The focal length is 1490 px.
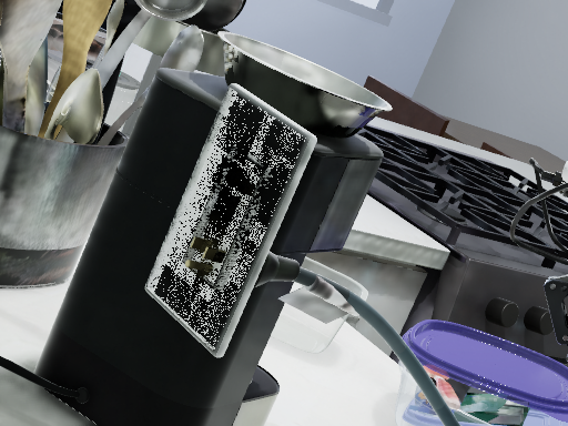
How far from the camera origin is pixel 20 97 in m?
1.22

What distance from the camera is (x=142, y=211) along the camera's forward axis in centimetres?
104.1

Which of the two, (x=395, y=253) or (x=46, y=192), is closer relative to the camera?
(x=46, y=192)

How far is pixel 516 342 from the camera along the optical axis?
7.556 ft

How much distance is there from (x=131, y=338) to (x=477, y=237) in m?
1.43

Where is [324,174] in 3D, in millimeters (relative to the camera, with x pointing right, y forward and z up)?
(28, 1031, 26)

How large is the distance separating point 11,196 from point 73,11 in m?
0.22

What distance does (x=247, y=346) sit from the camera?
1057 mm

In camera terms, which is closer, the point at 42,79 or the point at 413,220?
the point at 42,79

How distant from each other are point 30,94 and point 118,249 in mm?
330

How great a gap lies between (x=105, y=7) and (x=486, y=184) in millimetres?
1550

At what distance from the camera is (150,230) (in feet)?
3.41

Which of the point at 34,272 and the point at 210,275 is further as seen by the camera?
the point at 34,272

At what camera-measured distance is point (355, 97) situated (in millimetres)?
1131

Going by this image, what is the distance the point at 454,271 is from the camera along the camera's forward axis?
2.21 m

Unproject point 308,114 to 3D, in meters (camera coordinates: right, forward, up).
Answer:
(0.017, 1.039, 0.068)

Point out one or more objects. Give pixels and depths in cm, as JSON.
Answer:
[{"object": "speckled rectangular panel", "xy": [227, 183], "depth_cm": 74.9}, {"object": "purple lid", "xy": [543, 373], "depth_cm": 138.3}, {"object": "black power cord", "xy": [23, 374], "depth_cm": 107.2}, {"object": "dark cable", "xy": [325, 305], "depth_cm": 82.1}]

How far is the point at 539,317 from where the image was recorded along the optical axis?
7.457 feet
